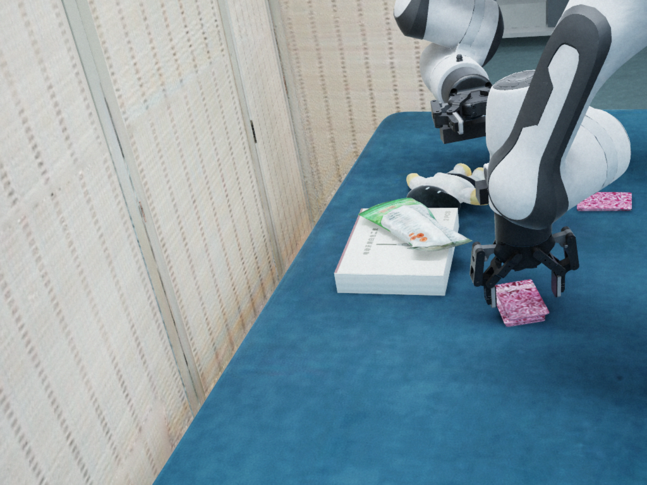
The pink marbled block seen at (513, 297) has a depth from the camera of 1.14 meters.
Pixel (105, 481) appears at a camera distance of 0.96 meters.
The estimated depth of pixel (294, 195) from the camera is 1.95 meters.
The distance from the camera to pixel (318, 189) is 2.12 meters.
The real-world distance between the pink marbled block seen at (513, 297) and pixel (105, 481) is approximately 0.62 meters.
Ranking pixel (263, 31) and pixel (429, 435) by depth, the farther comes out as pixel (263, 31).
